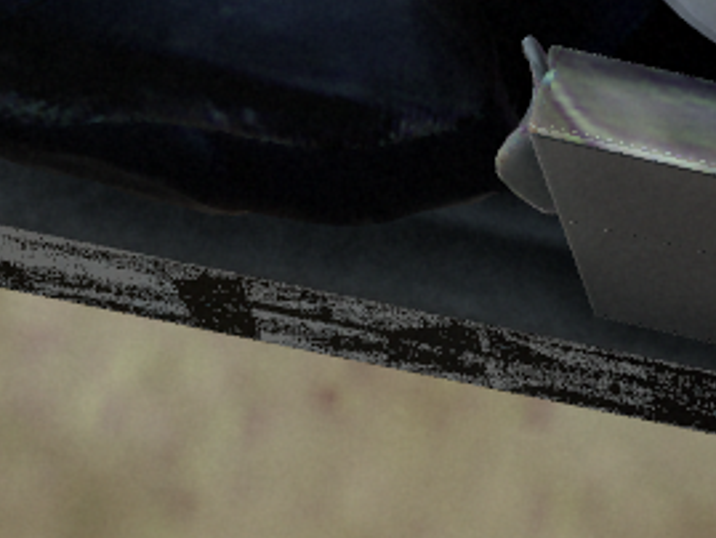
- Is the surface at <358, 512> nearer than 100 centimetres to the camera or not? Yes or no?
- no
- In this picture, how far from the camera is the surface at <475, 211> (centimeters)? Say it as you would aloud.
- one hundred four centimetres
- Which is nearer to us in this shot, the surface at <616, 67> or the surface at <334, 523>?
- the surface at <616, 67>
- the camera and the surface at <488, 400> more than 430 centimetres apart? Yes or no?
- no
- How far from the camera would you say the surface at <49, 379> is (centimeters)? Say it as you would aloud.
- two hundred eight centimetres
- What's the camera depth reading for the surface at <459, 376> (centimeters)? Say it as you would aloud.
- one hundred six centimetres
